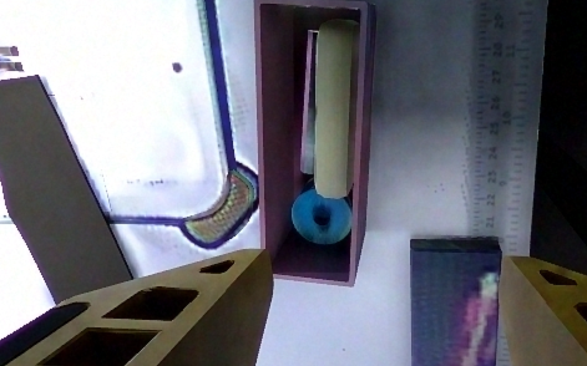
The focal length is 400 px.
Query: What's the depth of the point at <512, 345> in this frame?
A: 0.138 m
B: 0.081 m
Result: B: 0.081 m
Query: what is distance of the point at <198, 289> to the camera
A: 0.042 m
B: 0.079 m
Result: B: 0.079 m
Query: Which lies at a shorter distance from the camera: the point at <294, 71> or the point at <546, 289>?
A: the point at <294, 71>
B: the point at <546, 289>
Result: B: the point at <546, 289>
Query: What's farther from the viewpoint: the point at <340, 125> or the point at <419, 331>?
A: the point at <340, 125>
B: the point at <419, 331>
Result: B: the point at <419, 331>
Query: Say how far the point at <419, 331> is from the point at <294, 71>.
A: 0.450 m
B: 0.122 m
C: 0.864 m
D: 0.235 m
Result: B: 0.122 m
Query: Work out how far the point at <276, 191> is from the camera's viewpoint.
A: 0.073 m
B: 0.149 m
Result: B: 0.149 m
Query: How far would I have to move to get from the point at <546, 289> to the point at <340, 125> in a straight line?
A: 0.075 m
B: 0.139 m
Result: A: 0.075 m
